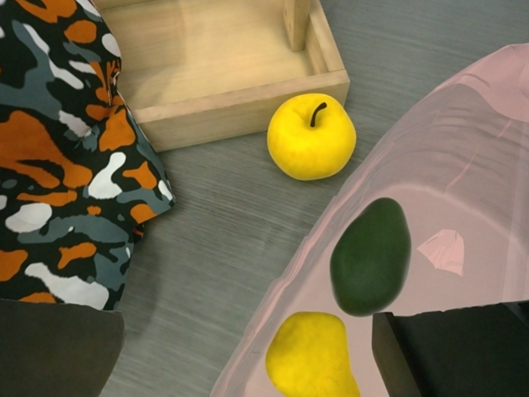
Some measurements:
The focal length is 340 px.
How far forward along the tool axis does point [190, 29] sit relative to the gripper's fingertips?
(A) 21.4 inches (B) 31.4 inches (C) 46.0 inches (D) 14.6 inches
(D)
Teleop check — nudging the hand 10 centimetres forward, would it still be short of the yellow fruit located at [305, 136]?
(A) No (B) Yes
(B)
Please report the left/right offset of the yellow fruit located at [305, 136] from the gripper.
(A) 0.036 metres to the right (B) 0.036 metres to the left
(A)
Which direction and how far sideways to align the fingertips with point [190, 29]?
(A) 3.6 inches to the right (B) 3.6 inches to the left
(B)
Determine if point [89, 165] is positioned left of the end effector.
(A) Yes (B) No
(A)
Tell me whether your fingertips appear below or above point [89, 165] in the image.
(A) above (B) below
(B)
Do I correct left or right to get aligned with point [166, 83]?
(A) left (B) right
(A)
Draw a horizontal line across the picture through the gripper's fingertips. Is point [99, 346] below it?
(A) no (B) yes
(B)
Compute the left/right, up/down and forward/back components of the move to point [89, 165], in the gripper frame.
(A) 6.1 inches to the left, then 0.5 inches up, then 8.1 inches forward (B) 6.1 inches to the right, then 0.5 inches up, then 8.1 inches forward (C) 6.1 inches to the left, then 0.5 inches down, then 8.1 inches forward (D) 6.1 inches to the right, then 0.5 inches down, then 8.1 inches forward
(C)
